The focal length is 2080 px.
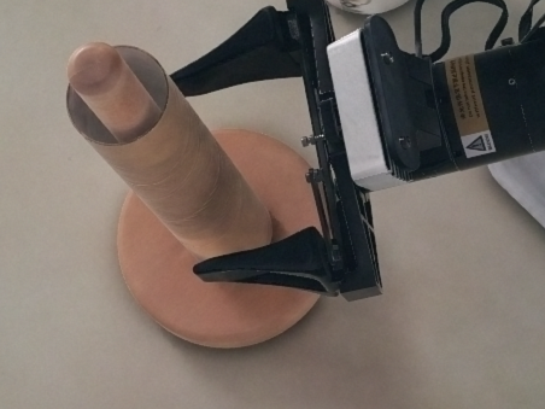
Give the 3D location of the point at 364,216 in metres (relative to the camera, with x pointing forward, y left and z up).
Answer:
(1.069, -0.047, -0.006)

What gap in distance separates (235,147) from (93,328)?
0.137 metres

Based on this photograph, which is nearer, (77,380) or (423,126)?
(423,126)

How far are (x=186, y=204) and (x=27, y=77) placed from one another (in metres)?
0.248

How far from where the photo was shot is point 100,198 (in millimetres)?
1253

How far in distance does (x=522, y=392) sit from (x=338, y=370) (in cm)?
10.6

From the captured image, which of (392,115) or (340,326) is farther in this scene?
(340,326)

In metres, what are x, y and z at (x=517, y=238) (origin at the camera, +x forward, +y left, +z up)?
(1.202, -0.141, -0.019)

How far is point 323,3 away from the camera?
110.5cm

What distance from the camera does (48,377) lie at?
4.040 ft

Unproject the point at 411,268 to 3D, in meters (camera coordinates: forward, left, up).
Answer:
(1.209, -0.081, -0.037)

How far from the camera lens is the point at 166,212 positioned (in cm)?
108.4

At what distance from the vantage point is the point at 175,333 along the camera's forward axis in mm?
1210

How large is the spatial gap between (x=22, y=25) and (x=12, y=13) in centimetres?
1.1

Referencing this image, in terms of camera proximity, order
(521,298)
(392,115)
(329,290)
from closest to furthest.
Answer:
(392,115) → (329,290) → (521,298)

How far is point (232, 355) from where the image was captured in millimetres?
1215

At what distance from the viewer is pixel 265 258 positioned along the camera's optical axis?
1058 mm

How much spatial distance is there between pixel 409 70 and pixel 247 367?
258 mm

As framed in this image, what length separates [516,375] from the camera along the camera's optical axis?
118.3cm

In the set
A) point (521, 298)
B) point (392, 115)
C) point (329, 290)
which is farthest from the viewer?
point (521, 298)

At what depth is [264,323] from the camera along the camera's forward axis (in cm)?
119.4

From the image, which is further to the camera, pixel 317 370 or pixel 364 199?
pixel 317 370
